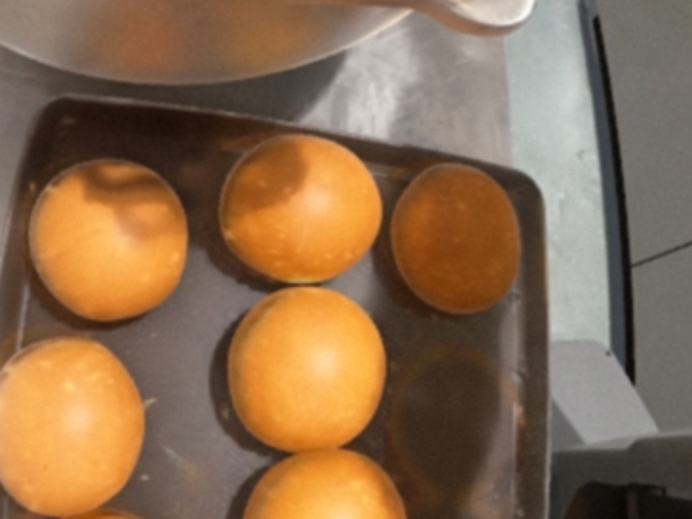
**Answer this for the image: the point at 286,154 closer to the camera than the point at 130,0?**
No.

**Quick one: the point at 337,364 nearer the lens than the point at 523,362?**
Yes.

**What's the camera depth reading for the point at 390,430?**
15.2 inches.

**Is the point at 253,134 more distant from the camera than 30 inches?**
No.

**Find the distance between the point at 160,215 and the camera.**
12.8 inches.

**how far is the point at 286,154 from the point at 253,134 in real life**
2.5 inches.

